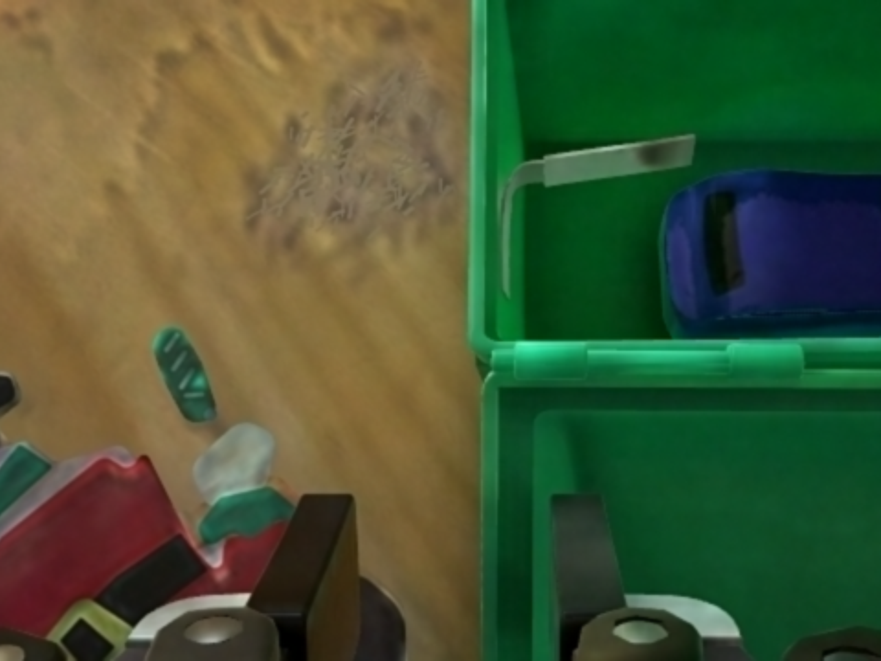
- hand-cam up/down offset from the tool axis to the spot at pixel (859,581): Down 1.7 centimeters.
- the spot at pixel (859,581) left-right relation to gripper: Right.
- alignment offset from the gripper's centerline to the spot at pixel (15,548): Left 8.1 centimeters / down 1.7 centimeters.
